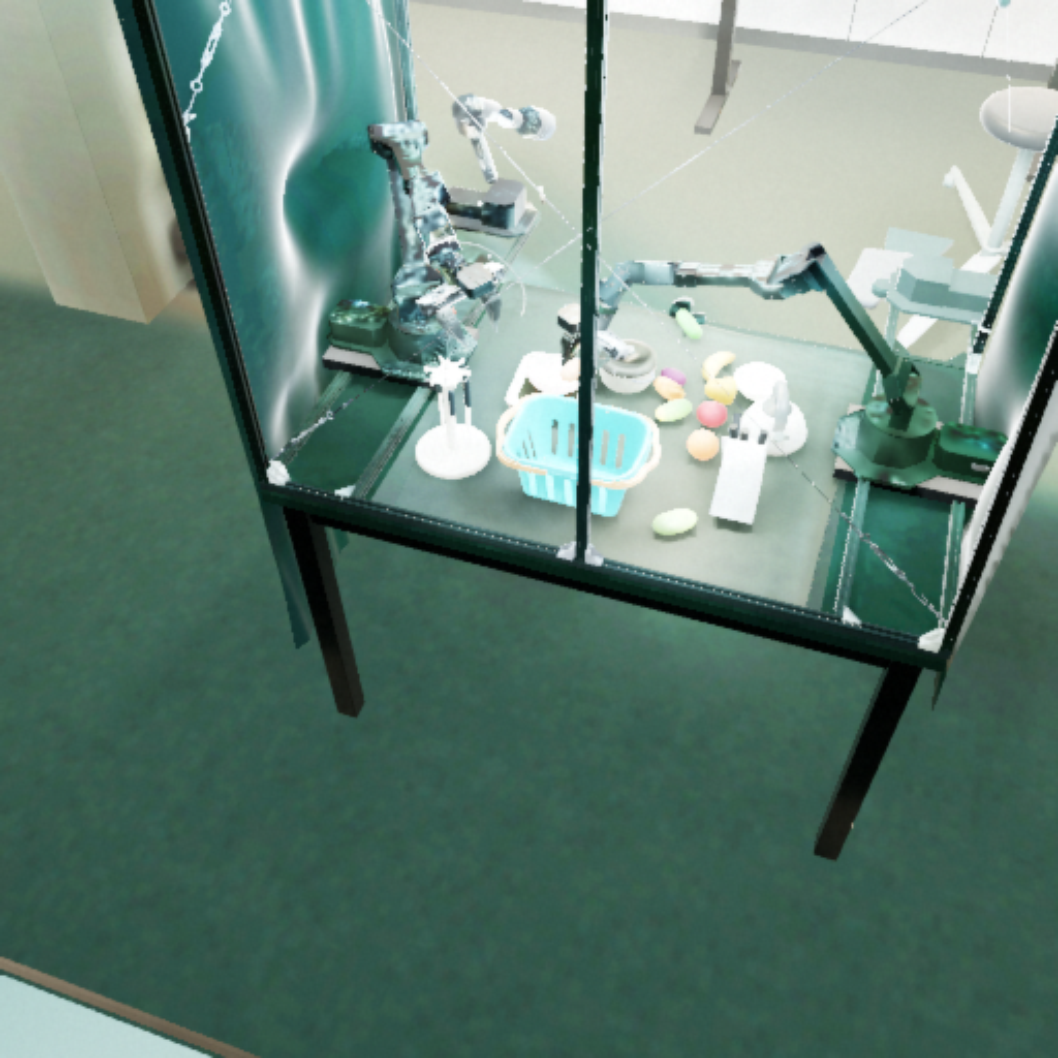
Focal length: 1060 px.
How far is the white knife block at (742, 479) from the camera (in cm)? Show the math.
Real size ~ 7.1 cm
Edges: (719, 474), (760, 483)
Size in the image = sqrt((760 - 719)**2 + (483 - 474)**2) = 42 px
Depth = focal length * real size / size in the image = 1060 * 7.1 / 42 = 179.2 cm
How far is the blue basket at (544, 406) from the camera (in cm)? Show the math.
Real size ~ 18.7 cm
Edges: (535, 495), (538, 393)
Size in the image = sqrt((538 - 535)**2 + (495 - 393)**2) = 102 px
Depth = focal length * real size / size in the image = 1060 * 18.7 / 102 = 194.3 cm
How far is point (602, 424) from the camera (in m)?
1.920
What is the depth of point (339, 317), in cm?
214.8
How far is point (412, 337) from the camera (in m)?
2.074
